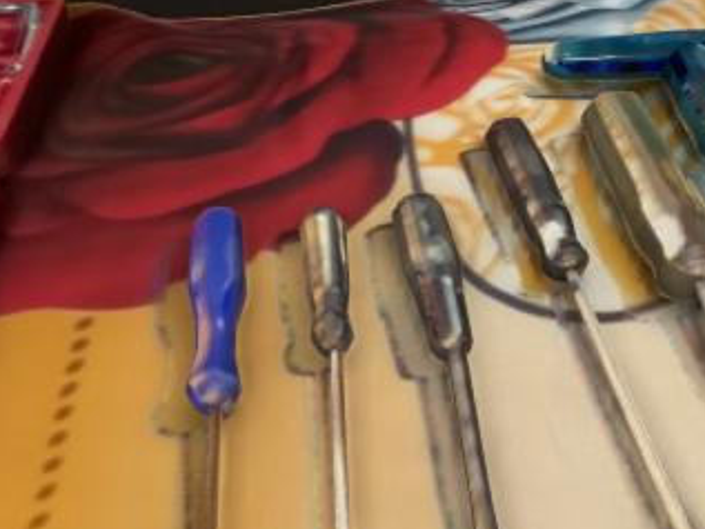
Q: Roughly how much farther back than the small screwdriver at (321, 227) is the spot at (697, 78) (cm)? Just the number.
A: 4.8
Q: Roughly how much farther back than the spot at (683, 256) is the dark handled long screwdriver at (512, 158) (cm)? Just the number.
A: 4.0
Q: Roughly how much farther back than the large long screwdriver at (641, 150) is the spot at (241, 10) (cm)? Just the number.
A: 116.5
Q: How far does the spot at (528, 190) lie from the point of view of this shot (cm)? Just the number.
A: 28.8
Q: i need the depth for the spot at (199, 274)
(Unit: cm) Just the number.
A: 25.8
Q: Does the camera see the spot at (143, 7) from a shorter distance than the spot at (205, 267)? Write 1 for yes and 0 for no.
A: 0
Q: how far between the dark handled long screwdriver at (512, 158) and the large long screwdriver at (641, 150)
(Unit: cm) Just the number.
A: 4.4
